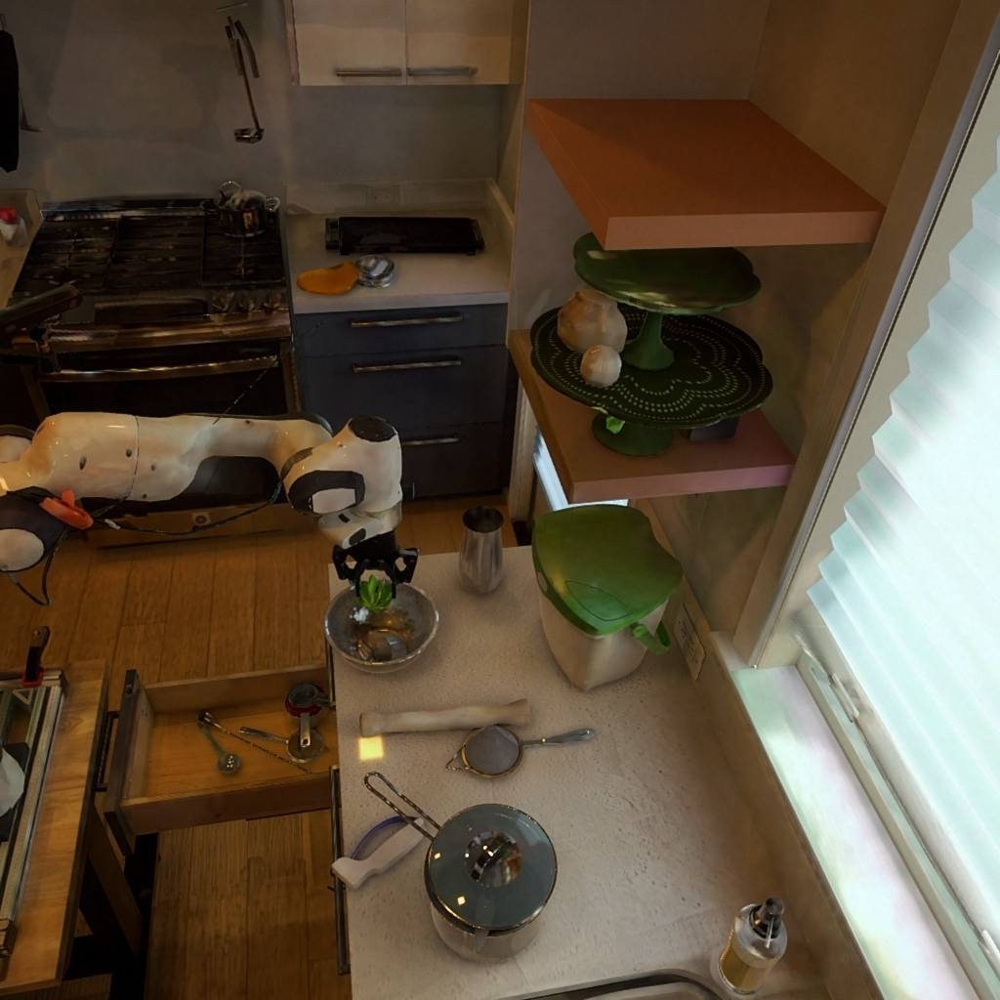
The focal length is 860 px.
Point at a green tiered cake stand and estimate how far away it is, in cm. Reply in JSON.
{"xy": [727, 384], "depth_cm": 108.1}
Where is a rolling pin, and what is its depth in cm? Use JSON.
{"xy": [377, 725], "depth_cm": 139.0}
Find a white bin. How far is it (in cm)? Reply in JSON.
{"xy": [610, 602], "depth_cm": 136.0}
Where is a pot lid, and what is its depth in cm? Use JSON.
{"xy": [481, 868], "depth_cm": 110.3}
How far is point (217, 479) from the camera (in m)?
2.779
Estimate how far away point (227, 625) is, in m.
2.742
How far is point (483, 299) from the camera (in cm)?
262.7
